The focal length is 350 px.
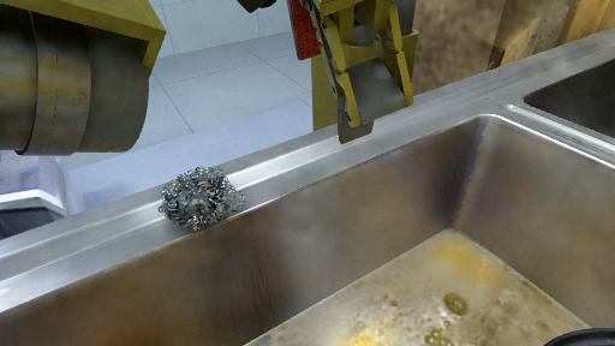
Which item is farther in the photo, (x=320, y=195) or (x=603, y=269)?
(x=603, y=269)

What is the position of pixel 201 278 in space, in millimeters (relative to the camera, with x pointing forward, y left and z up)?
(295, 89, -88)

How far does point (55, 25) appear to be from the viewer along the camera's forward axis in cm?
16.2

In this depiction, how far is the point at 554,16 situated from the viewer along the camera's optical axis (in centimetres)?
105.6

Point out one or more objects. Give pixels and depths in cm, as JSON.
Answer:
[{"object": "grey steel wool scrubber", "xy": [197, 201], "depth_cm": 26.0}]

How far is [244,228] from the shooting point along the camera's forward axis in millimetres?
292

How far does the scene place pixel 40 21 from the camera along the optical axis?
0.158 meters

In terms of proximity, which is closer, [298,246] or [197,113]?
[298,246]

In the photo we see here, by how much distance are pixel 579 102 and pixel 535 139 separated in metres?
0.245

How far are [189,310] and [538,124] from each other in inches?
15.91

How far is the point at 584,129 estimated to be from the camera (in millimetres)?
366

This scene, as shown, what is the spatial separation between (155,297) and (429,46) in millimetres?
1313

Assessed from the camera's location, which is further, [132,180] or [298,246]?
[132,180]

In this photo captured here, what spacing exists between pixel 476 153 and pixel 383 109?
30.6cm

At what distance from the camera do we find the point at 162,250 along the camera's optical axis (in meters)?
0.260

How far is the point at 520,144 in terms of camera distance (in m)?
0.382

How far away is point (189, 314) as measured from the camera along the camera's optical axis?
31.0cm

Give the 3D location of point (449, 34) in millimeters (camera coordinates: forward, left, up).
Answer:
(1219, -494, 481)
